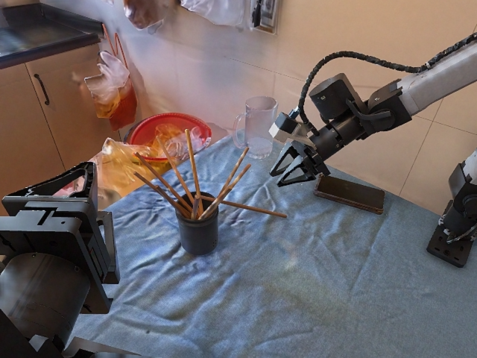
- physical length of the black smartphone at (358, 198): 6.3 inches
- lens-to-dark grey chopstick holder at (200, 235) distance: 23.6 inches
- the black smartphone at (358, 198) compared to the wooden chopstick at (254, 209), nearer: the wooden chopstick
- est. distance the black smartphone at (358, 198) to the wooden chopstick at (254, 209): 10.7 inches
